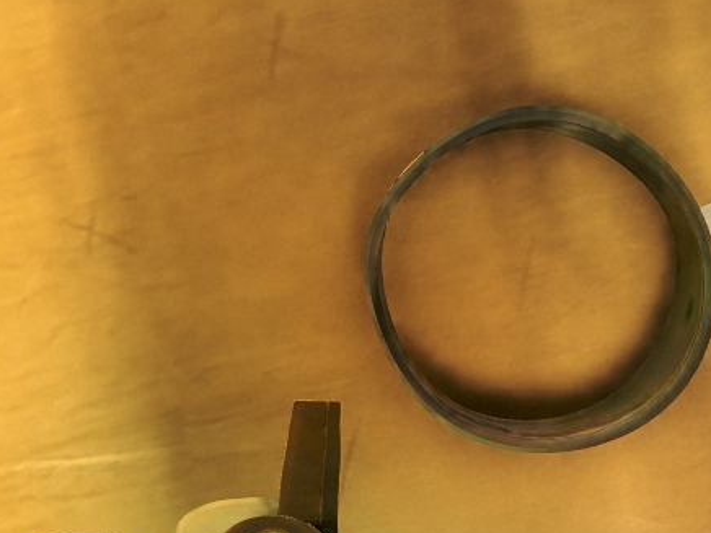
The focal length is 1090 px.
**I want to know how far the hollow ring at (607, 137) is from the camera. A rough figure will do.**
It's roughly 0.26 m from the lens.

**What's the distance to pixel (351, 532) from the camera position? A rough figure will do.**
It's about 0.29 m away.

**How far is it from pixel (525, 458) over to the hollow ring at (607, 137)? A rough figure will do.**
Best guess: 0.09 m.

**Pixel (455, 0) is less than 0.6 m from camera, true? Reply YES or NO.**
YES.

